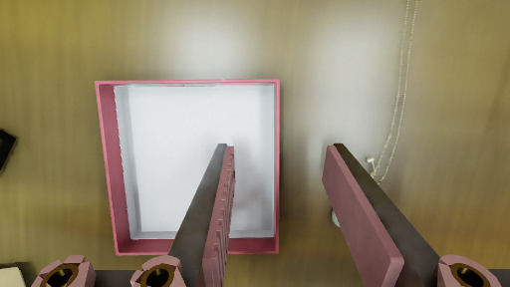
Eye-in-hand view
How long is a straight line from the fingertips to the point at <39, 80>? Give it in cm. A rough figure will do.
Approx. 13 cm
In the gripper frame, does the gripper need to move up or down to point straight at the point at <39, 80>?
Up
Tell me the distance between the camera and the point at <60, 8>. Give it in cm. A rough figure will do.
Approx. 12 cm
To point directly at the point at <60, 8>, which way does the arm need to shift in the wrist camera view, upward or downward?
Up
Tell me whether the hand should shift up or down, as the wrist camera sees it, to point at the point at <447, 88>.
Up
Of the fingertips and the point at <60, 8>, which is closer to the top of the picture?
The point at <60, 8>
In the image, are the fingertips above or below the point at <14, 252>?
Above
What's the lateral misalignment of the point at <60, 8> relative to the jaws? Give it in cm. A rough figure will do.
11 cm left
